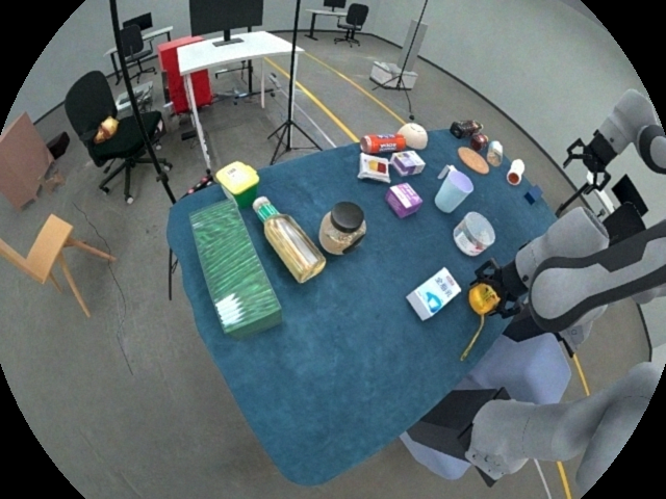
Length of the straight line joining the white milk carton at <440, 289> and the clear jar at <333, 245>?
Answer:
That's roughly 243 mm.
Length of the straight line joining the tape measure at <480, 303> and the surface at <488, 167>?
Answer:
That's roughly 655 mm.
Length of the straight line joining the surface at <464, 437> and the large dark bottle at <469, 125>?
Answer:
That's roughly 1151 mm.
Length of the straight line joining the surface at <284, 251> and the surface at <485, 406>?
Answer:
That's roughly 547 mm.
